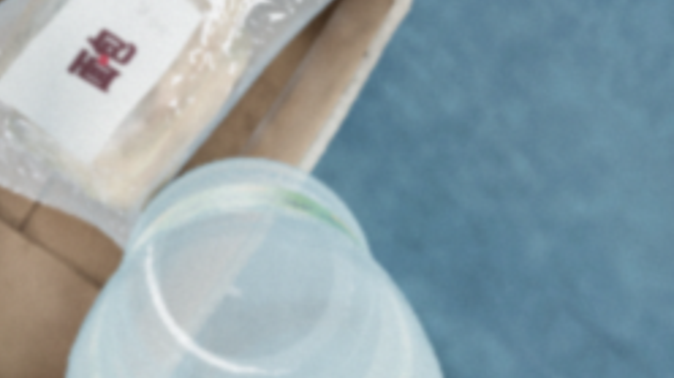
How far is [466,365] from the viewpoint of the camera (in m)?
0.56

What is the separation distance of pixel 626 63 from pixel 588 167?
0.146 ft

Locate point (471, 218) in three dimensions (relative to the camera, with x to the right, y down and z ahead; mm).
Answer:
(56, 13, 548)

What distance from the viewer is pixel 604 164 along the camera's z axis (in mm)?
547

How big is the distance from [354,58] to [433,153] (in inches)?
5.96

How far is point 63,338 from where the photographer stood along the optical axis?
0.54 meters

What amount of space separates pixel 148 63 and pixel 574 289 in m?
0.20

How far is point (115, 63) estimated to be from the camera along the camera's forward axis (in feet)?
1.57

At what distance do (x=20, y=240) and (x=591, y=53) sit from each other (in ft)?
0.81

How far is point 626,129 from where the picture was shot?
54.6cm

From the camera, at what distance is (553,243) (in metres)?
0.55

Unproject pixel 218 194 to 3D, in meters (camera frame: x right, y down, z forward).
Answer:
(-0.025, 0.001, 0.277)

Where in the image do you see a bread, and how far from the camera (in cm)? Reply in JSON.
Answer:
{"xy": [148, 77], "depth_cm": 48.1}

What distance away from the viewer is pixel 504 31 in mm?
537

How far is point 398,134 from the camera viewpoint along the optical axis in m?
0.54
